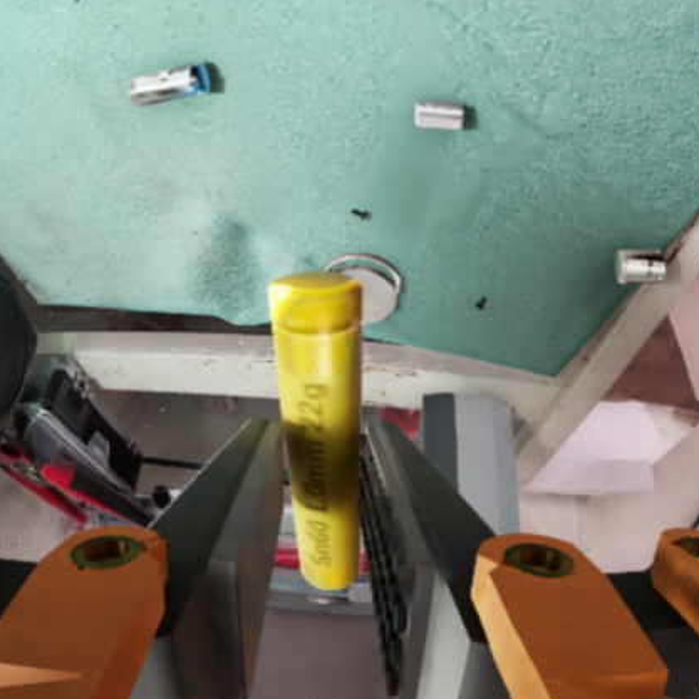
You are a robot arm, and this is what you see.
Question: The spot at pixel (331,262) vs the yellow solder tube @ (300,307): how much deeper into the scene is the first in cm?
Answer: 14.3 cm

Question: In this photo, does the spot at pixel (113,269) lie less than 11 cm from the point the shot was taken from? True or false?
Answer: False

Question: The spot at pixel (619,12): more than 8 cm from the lens or not? True or false?
Answer: True

Question: Out of the spot at pixel (488,342) and the spot at pixel (282,183), which is closer in?
Answer: The spot at pixel (282,183)

Question: In this picture, how far from the camera is the spot at pixel (542,272) in cm?
Answer: 22.7 cm

